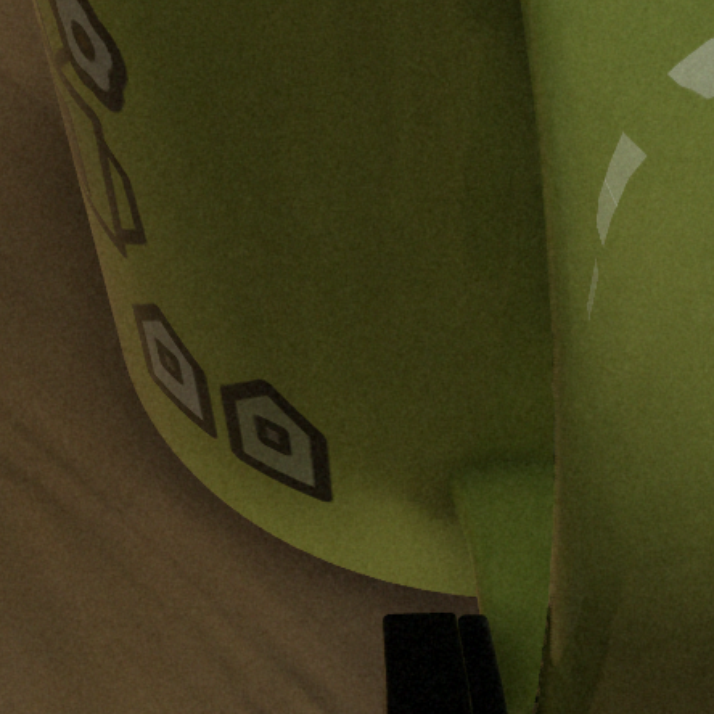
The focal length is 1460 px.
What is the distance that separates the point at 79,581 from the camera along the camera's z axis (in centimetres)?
15.2

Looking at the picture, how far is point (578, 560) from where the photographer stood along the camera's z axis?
0.206ft

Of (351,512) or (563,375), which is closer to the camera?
(563,375)

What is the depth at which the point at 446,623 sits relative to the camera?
3.80 inches

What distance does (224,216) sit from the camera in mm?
105

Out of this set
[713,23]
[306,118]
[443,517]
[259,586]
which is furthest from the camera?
[259,586]

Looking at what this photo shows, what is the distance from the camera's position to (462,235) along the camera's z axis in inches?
3.83

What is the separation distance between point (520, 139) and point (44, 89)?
10.5 cm

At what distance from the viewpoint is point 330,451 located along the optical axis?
0.397 ft

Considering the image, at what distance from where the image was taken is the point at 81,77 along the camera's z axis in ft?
0.359

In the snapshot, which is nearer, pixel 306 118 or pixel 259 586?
pixel 306 118

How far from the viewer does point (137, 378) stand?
14.4 cm

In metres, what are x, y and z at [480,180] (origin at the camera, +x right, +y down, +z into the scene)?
(0.008, -0.011, 0.093)

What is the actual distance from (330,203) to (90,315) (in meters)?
0.074

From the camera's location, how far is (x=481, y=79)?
0.087 metres

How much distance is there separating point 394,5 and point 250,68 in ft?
0.040

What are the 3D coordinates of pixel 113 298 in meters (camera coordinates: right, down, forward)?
(-0.023, -0.006, 0.137)

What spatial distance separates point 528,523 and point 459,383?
0.013 m

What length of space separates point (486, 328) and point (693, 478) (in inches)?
1.79

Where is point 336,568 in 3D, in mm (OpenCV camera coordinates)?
(-2, 22, 153)

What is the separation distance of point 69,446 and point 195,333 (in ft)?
0.143

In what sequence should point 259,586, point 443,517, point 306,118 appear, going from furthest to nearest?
point 259,586
point 443,517
point 306,118

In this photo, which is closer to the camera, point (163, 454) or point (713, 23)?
point (713, 23)
